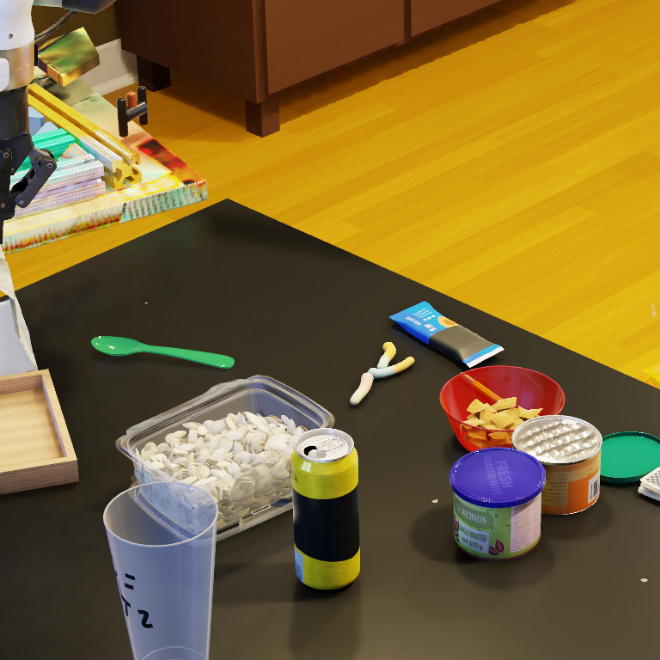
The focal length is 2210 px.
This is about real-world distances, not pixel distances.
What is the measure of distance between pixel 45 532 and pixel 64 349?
34.3 centimetres

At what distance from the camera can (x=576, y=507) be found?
6.773 feet

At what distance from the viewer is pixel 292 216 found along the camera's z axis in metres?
4.278

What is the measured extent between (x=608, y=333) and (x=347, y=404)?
1667 millimetres

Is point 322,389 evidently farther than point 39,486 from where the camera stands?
Yes

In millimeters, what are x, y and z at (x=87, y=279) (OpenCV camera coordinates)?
(-275, -57, 2500)

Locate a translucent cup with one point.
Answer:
[179, 581]

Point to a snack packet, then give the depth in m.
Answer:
(452, 333), 2.342 m

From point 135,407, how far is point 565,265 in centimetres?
193.4

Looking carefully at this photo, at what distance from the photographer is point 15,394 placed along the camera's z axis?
2.270 metres

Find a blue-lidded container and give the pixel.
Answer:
(511, 528)

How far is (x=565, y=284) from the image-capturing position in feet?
13.160

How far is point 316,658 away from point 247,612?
91 millimetres

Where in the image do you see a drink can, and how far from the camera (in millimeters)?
(337, 522), 1926 millimeters

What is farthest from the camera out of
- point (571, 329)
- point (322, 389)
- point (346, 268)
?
point (571, 329)

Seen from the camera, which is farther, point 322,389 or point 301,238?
point 301,238

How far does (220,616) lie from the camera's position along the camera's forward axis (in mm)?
1946

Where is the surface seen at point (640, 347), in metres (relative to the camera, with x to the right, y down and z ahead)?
(0.535, 0.030, 3.805)

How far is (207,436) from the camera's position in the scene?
2.118m

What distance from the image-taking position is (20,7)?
7.075 ft

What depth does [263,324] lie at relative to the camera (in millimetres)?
2400
